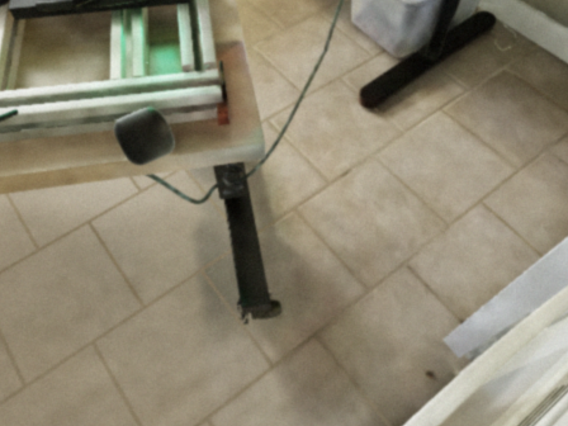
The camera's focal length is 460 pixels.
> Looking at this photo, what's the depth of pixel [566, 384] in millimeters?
about 338 mm
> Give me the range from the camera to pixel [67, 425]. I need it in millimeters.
about 1013 mm
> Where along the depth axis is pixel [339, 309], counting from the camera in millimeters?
about 1154 mm
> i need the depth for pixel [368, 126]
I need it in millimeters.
about 1451 mm
